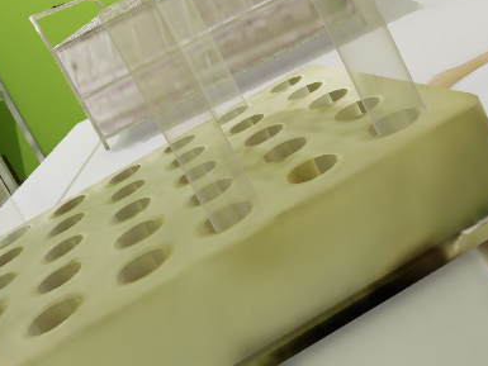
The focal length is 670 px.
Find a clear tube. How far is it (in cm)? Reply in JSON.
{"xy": [374, 55], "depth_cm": 13.7}
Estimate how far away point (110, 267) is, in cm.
15.0
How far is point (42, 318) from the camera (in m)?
0.145
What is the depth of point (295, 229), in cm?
13.0
